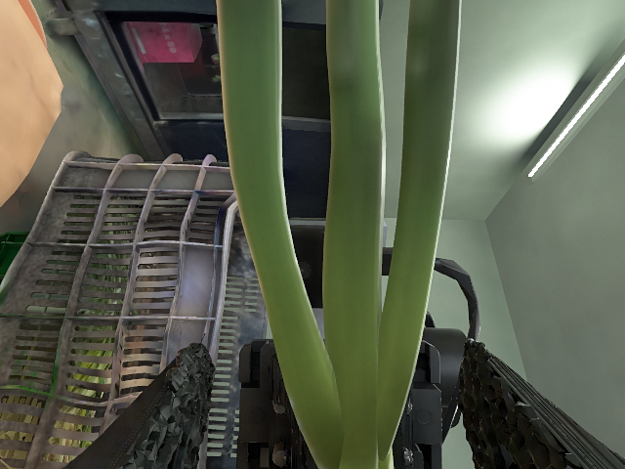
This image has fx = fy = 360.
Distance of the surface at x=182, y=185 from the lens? About 57.4 cm from the camera.
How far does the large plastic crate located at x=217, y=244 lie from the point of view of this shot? Its depth is about 52.3 cm.
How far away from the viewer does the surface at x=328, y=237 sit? It's about 8.4 cm away.
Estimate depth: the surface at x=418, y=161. Close to 8.4 cm.
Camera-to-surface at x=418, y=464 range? It's 16.9 cm away.
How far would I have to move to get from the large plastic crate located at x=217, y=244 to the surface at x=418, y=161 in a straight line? 46.9 cm or so.
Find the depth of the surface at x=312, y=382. Somewhere near 8.3 cm.
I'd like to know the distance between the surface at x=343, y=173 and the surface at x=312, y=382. I'd say 4.8 cm.
